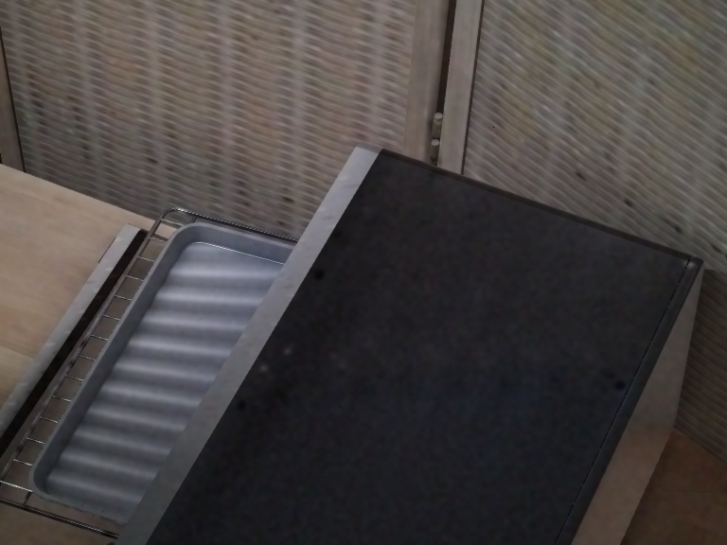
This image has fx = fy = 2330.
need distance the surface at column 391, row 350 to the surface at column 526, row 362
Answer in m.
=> roughly 0.09 m
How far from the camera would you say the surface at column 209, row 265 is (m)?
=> roughly 1.66 m
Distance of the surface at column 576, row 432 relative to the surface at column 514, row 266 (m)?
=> roughly 0.13 m
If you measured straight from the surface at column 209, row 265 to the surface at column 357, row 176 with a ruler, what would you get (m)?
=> roughly 0.16 m
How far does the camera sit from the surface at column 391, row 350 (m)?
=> roughly 1.47 m
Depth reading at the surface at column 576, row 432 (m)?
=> roughly 1.43 m
